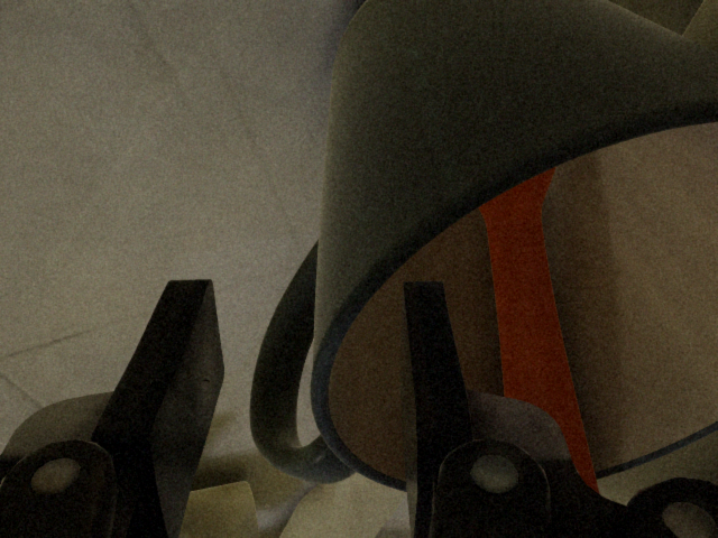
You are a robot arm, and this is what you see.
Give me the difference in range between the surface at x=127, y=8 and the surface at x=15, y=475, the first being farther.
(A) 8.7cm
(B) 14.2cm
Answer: (A)
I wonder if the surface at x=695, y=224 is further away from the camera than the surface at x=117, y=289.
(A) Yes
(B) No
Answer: (B)
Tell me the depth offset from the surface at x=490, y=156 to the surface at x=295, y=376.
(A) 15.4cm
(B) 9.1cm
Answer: (B)
